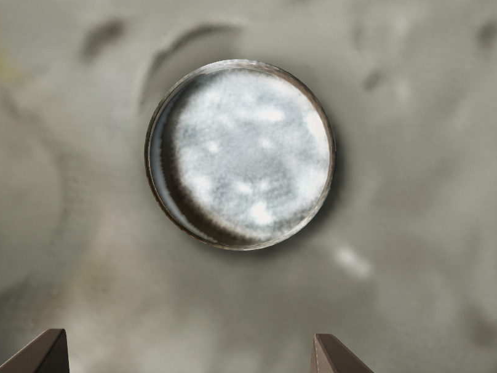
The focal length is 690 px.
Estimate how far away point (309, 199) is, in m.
0.340
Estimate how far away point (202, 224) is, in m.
0.338
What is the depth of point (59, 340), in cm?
10.6
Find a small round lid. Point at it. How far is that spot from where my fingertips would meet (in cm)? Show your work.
Where the fingertips would meet: pixel (189, 360), depth ≈ 11.5 cm
Small round lid: pixel (218, 128), depth ≈ 34.2 cm
Forward = object depth − fingertip depth = 34.2 − 11.5 = 22.7 cm
Right of the fingertips ≈ 0.8 cm
Down from the fingertips ≈ -5.5 cm
Total distance = √(forward² + right² + down²) = √(22.7² + 0.8² + (-5.5)²) = 23.4 cm
